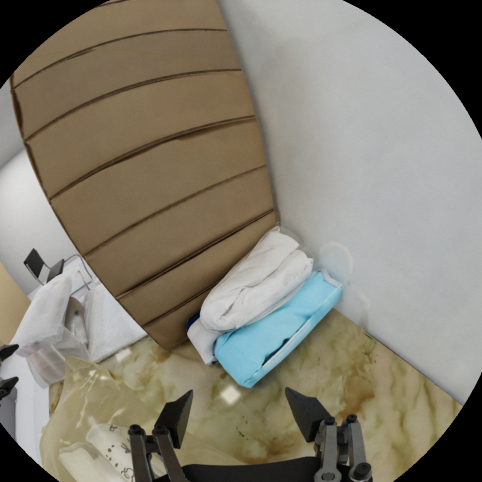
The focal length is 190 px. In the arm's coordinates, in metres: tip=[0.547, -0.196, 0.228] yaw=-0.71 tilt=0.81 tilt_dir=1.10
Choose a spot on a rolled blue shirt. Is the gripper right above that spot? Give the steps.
Rolled blue shirt: pixel (234, 348)
Spot straight below the gripper: (259, 409)
Offset right in the image ≈ -0.026 m
Offset up in the image ≈ 0.093 m
Image right, in the arm's axes = (cos(yaw), sin(yaw)) = (cos(-0.71), sin(-0.71)) = (0.758, -0.652)
Image up, in the arm's axes = (-sin(yaw), cos(yaw)) = (0.652, 0.758)
Move = offset right × image right + offset up × image up = -0.026 × (0.758, -0.652) + 0.093 × (0.652, 0.758) = (0.041, 0.087) m
New position = tip + move = (0.547, -0.196) + (0.041, 0.087) = (0.588, -0.109) m
Length of the move = √(0.041² + 0.087²) = 0.096 m
Lined up (within 0.02 m)? 0.096 ≥ 0.02, so no
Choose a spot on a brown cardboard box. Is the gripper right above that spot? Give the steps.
Brown cardboard box: pixel (160, 301)
Spot straight below the gripper: (259, 409)
Offset right in the image ≈ -0.130 m
Offset up in the image ≈ 0.152 m
Image right, in the arm's axes = (cos(yaw), sin(yaw)) = (cos(-0.71), sin(-0.71)) = (0.758, -0.652)
Image up, in the arm's axes = (-sin(yaw), cos(yaw)) = (0.652, 0.758)
Move = offset right × image right + offset up × image up = -0.130 × (0.758, -0.652) + 0.152 × (0.652, 0.758) = (0.001, 0.200) m
New position = tip + move = (0.547, -0.196) + (0.001, 0.200) = (0.548, 0.004) m
Length of the move = √(0.001² + 0.200²) = 0.200 m
Lined up (within 0.02 m)? 0.200 ≥ 0.02, so no
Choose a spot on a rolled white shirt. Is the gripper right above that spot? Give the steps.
Rolled white shirt: pixel (250, 277)
Spot straight below the gripper: (259, 409)
Offset right in the image ≈ 0.018 m, after correcting for the viewing angle (in raw pixels, the point is left of the landing spot)
Offset up in the image ≈ 0.187 m
Image right, in the arm's axes = (cos(yaw), sin(yaw)) = (cos(-0.71), sin(-0.71)) = (0.758, -0.652)
Image up, in the arm's axes = (-sin(yaw), cos(yaw)) = (0.652, 0.758)
Move = offset right × image right + offset up × image up = 0.018 × (0.758, -0.652) + 0.187 × (0.652, 0.758) = (0.136, 0.130) m
New position = tip + move = (0.547, -0.196) + (0.136, 0.130) = (0.683, -0.066) m
Length of the move = √(0.136² + 0.130²) = 0.188 m
Lined up (within 0.02 m)? 0.188 ≥ 0.02, so no
